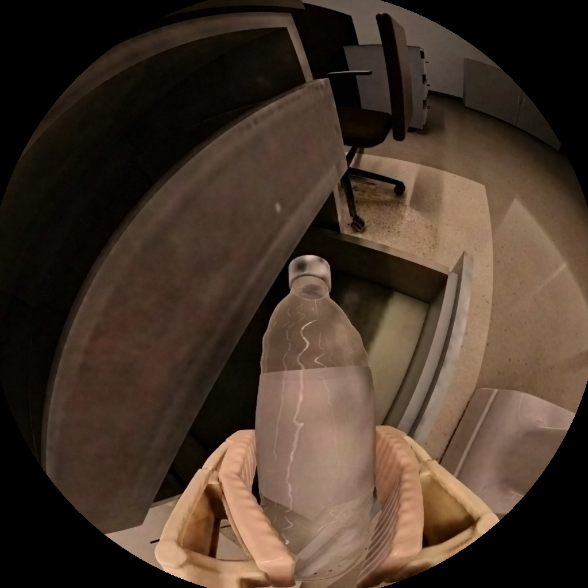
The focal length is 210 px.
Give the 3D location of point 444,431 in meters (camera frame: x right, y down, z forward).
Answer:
(0.537, 0.490, 0.503)

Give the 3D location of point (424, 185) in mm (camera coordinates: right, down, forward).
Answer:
(800, -663, 1002)

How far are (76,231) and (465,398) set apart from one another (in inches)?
52.89

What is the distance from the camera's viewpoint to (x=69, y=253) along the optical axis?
1.064ft

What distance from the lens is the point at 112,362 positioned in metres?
0.085

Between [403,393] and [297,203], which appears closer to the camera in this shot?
[297,203]

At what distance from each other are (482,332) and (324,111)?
3.009 feet

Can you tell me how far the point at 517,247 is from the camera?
2.174ft

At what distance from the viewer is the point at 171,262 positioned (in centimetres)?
10.6

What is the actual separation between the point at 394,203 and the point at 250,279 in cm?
112.4

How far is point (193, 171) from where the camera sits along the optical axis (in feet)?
0.309

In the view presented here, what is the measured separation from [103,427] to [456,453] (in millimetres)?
798

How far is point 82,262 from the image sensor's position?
36.9 cm

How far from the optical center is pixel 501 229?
0.733 m

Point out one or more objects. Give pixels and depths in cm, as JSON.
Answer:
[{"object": "clear plastic bottle", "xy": [316, 497], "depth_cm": 6.1}, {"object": "office chair", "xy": [352, 124], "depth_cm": 61.6}]

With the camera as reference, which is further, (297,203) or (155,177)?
(155,177)

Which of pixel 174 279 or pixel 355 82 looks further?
pixel 355 82

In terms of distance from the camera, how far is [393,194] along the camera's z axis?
1031 millimetres
